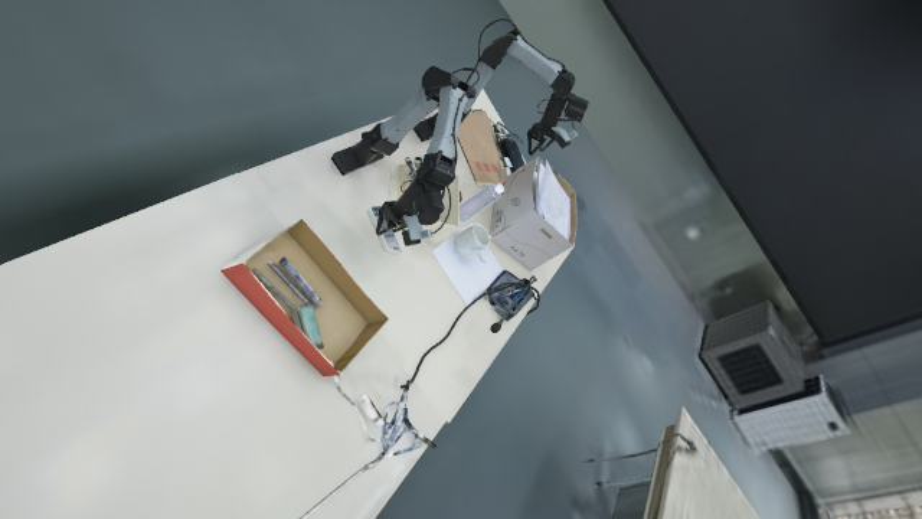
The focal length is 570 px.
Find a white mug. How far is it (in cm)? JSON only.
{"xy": [470, 235], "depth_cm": 187.0}
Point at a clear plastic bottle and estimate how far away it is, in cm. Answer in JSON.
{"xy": [470, 209], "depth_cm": 189.3}
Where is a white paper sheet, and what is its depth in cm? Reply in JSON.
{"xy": [470, 284], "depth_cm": 190.1}
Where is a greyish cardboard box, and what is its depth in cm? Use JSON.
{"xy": [520, 237], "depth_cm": 207.6}
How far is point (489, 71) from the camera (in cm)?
190.4
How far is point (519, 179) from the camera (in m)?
2.173
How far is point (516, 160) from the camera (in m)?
2.437
